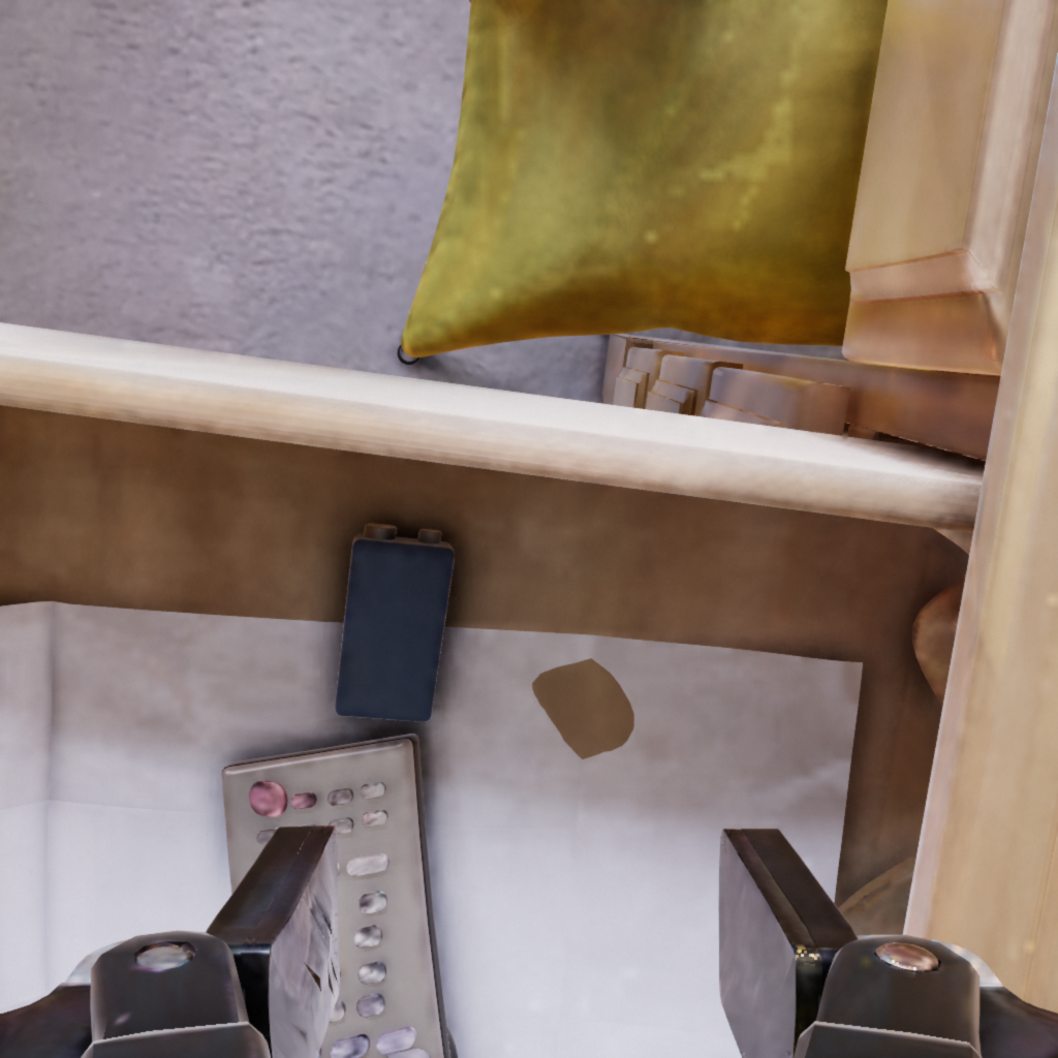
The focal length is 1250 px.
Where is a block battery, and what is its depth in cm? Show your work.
Pixel: (384, 593)
Edge pixels: (384, 718), (404, 537)
Apparent span = sqrt((404 - 384)**2 + (718 - 537)**2) = 182 px
Actual span ~ 4.6 cm
Distance from the camera = focal length * actual span / apparent span = 1250 * 4.6 / 182 = 31.6 cm
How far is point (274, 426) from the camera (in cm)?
21.1
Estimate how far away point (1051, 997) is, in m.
0.178
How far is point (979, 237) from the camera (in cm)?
21.1
